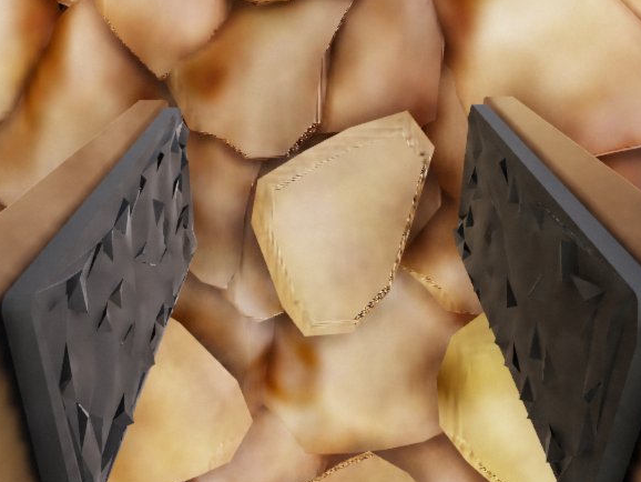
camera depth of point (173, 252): 3.1 in.
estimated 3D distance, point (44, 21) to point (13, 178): 1.1 in.
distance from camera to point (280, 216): 3.6 in.
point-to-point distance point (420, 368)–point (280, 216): 1.6 in.
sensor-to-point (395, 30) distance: 4.1 in.
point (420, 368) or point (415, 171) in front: Point (415, 171).
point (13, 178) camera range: 4.2 in.
